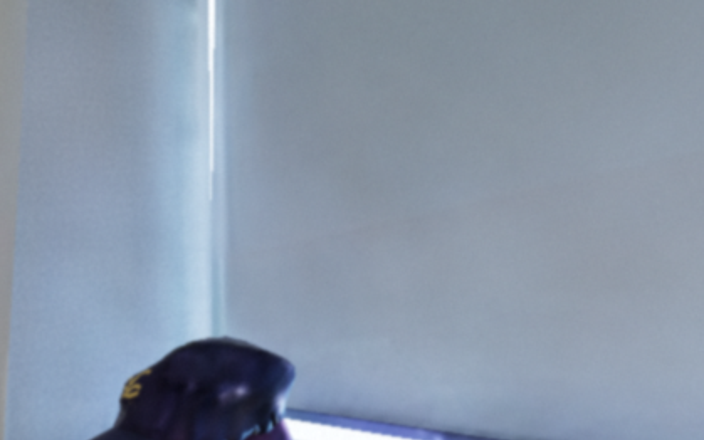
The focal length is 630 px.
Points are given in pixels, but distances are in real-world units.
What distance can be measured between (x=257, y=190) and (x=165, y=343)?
298 millimetres

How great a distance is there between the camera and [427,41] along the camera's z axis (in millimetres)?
849

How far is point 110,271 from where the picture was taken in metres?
0.964

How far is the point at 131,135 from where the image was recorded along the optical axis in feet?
3.344

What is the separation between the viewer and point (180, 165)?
109.4 cm

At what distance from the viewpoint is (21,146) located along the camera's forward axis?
86.6 centimetres

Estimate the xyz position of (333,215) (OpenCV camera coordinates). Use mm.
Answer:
(-37, -11, 936)

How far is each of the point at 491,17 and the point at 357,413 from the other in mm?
548

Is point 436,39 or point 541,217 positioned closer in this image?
point 541,217

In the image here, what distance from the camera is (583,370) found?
2.336 feet

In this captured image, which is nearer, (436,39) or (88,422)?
(436,39)

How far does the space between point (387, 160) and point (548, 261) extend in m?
0.252

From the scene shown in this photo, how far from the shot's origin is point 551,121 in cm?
74.2

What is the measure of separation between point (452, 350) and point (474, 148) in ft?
0.808

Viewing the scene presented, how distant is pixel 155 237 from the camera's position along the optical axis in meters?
1.037

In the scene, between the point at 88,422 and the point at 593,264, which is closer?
the point at 593,264

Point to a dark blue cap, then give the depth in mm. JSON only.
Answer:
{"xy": [220, 413], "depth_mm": 711}

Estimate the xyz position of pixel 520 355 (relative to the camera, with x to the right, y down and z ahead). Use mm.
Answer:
(176, 144, 754)
